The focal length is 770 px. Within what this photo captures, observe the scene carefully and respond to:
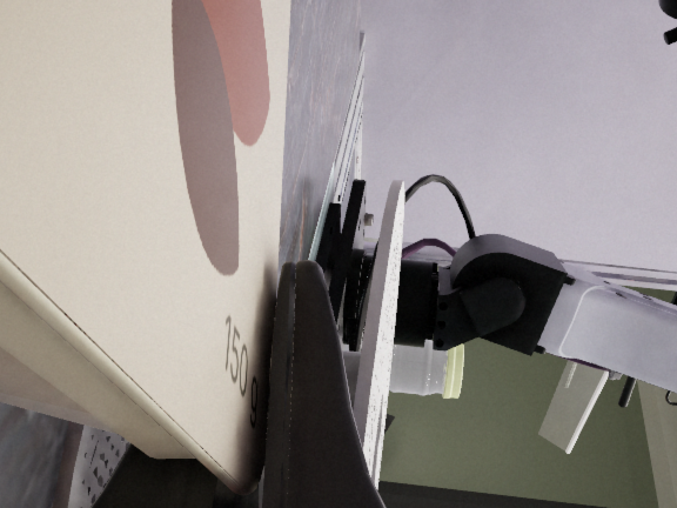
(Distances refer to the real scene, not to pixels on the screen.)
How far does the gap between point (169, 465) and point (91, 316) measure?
1.59 inches

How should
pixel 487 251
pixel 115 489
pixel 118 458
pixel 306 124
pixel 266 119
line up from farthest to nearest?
pixel 487 251 → pixel 306 124 → pixel 118 458 → pixel 266 119 → pixel 115 489

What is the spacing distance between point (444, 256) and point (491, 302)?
0.470 metres

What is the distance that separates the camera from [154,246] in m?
0.050

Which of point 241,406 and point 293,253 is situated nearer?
point 241,406

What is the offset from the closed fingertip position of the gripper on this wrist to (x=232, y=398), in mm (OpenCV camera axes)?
(0, 3, -37)

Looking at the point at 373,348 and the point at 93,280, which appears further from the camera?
the point at 373,348

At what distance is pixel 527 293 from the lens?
1.667 feet

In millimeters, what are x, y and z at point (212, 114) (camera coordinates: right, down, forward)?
(-11, -12, 68)

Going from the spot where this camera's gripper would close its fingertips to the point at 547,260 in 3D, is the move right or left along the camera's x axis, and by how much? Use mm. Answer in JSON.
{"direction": "right", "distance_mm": 154}

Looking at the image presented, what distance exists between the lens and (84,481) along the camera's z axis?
0.582ft

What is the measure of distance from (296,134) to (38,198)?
0.396 meters

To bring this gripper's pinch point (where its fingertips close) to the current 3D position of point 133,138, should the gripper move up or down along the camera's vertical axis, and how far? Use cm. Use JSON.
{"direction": "up", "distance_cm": 1.7}

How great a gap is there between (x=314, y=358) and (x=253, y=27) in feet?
0.129

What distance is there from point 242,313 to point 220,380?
12 millimetres

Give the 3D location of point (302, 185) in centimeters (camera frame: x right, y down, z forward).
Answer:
(-2.2, -4.2, 46.4)

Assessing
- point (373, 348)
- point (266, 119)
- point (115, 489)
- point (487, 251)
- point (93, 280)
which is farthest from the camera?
point (487, 251)

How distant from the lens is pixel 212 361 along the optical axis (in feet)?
0.216

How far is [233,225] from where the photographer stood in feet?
0.250

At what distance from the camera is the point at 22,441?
0.152m

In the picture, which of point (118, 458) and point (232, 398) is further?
point (118, 458)

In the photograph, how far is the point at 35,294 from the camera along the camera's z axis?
34 mm

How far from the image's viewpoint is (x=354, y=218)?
569mm

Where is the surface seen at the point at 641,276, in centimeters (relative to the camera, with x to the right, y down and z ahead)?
(37.5, 2.8, 94.2)

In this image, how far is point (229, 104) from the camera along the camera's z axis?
0.249 ft

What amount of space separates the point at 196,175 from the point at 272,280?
0.131 feet

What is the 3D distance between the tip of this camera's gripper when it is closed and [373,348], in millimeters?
68
